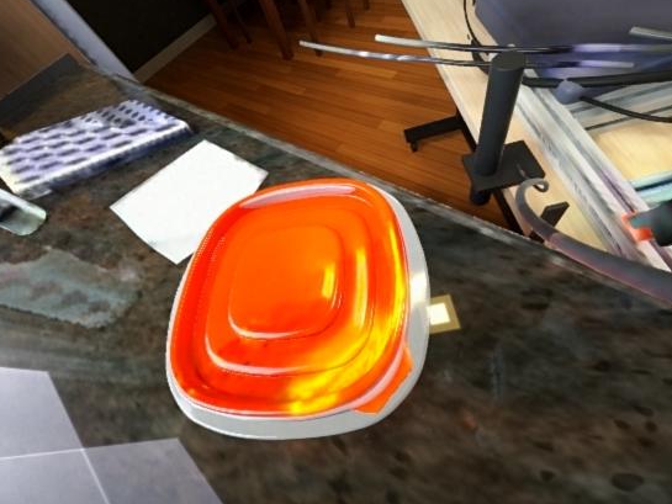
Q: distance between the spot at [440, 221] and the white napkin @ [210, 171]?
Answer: Roughly 0.312 m.
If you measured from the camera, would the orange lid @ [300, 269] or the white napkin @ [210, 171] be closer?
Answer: The orange lid.
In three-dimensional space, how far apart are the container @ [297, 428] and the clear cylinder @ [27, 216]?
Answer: It comes to 0.534 m.
